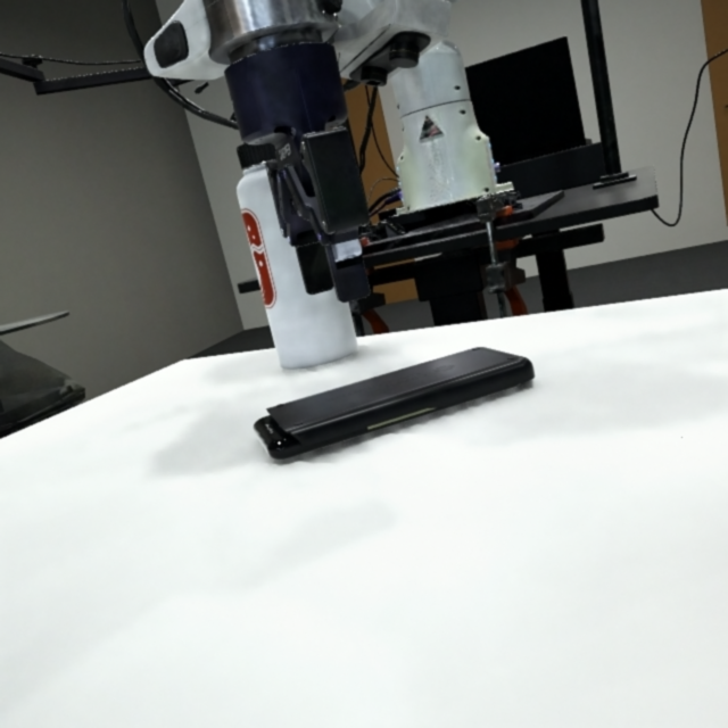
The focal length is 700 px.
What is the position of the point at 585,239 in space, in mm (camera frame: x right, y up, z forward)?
(297, 167, 942)

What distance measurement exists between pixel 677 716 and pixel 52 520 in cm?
38.9

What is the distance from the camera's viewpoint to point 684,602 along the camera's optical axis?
0.233 meters

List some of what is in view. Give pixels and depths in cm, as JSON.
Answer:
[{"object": "black rectangular slab", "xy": [444, 385], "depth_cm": 48.8}, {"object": "black calculator", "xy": [283, 446], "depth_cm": 45.8}]

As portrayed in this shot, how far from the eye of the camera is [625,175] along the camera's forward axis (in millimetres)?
1212

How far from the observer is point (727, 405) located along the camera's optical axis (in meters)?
0.391

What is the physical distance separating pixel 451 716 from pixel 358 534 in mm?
135

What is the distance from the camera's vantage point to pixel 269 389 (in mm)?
688

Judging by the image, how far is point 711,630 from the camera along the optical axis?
0.713ft

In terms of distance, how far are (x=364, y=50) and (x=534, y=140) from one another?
4.249 ft

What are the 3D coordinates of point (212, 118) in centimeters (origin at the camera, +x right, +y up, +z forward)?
(-13.2, 21.3, 61.0)

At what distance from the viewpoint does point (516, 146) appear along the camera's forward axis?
1.689m

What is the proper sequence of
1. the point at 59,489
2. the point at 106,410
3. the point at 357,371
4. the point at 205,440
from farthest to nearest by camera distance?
the point at 106,410
the point at 357,371
the point at 205,440
the point at 59,489

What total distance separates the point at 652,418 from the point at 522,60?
140.4 centimetres

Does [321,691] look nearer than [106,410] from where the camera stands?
Yes

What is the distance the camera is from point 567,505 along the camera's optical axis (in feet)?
1.043

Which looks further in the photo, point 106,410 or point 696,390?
point 106,410

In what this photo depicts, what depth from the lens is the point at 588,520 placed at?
0.986ft
